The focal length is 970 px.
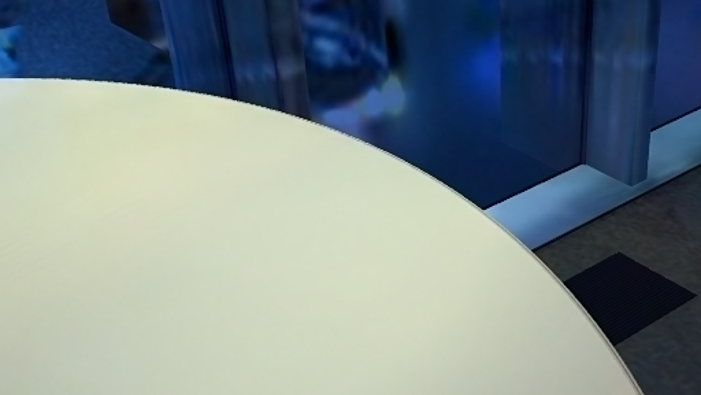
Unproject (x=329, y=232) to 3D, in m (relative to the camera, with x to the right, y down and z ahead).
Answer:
(-0.011, 0.018, 0.489)

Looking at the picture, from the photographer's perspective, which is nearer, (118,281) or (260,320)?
(260,320)

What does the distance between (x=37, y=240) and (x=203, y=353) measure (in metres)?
0.145

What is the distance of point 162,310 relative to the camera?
0.442 m

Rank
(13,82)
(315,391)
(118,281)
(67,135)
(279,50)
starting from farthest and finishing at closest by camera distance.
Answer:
(279,50) → (13,82) → (67,135) → (118,281) → (315,391)

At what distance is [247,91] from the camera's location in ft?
6.093

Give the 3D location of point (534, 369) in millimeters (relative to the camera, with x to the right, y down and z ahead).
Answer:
(73, 68, 382)

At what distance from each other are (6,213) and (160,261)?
11.4 cm

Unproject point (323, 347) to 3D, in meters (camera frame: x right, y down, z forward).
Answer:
(-0.011, 0.063, 0.407)

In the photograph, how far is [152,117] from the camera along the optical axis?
637 mm

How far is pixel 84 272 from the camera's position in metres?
0.477

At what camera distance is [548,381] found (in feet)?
1.231

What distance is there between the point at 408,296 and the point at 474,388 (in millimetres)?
69

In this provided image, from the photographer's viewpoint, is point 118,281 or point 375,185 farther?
point 375,185

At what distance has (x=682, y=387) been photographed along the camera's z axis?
186.6 centimetres

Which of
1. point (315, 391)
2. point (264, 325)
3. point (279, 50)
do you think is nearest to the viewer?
point (315, 391)

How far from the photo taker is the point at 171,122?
2.054 feet

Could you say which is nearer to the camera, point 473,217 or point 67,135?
point 473,217

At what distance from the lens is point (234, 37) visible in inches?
71.56

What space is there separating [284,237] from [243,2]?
130.9cm

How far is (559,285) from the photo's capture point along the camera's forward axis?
0.431 m

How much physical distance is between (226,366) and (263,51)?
54.26 inches
